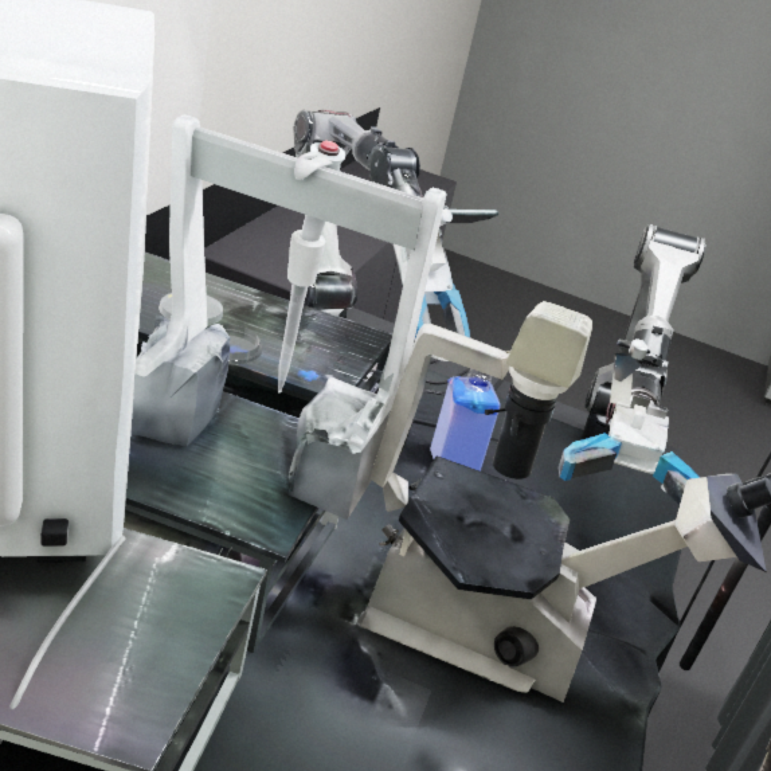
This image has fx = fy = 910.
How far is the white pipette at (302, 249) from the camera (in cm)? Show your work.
Physical size ≈ 3.6 cm
Edges: (290, 248), (322, 253)
Size in the image = √((322 − 290)² + (253 − 248)²) = 32 px
Distance = focal length × physical size ÷ size in the image = 910 × 3.6 ÷ 32 = 102.4 cm
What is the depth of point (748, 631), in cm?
244.6
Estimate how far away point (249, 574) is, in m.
0.93
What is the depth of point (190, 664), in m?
0.82
